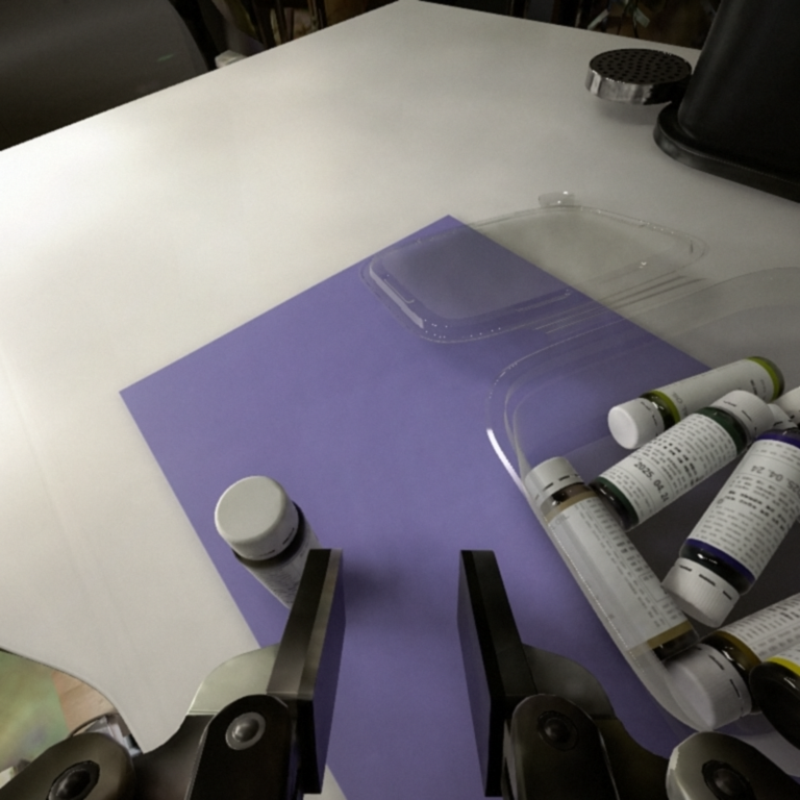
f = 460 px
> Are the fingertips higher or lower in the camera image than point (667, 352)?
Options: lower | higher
lower
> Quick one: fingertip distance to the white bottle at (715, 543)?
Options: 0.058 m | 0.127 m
0.127 m
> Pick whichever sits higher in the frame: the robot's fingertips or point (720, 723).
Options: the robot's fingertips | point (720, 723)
the robot's fingertips
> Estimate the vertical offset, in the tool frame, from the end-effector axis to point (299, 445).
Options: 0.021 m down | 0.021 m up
0.021 m down
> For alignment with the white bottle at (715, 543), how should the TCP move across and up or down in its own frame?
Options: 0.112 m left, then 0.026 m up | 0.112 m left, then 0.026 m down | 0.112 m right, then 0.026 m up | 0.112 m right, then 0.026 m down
0.112 m right, then 0.026 m down
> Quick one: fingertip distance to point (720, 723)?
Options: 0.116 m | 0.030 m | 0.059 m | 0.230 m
0.116 m
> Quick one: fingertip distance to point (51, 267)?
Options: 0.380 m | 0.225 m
0.380 m
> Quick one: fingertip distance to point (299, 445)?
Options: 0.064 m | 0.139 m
0.139 m
